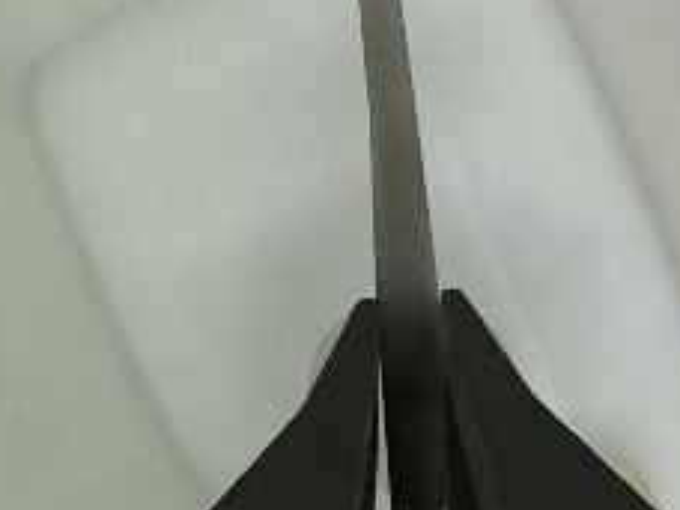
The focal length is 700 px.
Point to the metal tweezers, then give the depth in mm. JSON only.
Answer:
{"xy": [401, 231], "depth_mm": 112}

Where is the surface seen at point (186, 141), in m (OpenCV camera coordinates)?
(-0.053, -0.039, 0.237)

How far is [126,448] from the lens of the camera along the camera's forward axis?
22.0cm

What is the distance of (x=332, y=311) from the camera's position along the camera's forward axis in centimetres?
23.5

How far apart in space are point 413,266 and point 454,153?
4.70 inches

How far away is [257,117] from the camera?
23.2 cm

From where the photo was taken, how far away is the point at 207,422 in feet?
0.808

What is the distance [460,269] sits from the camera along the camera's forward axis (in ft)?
0.743

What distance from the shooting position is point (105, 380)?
22.6cm

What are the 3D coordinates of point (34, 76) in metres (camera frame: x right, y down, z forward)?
(-0.115, -0.066, 0.239)

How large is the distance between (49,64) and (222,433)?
0.494ft

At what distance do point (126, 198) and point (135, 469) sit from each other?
0.310ft

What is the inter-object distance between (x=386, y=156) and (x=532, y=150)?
120 mm

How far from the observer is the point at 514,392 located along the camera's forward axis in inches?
3.02

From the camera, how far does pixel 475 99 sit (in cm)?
22.0
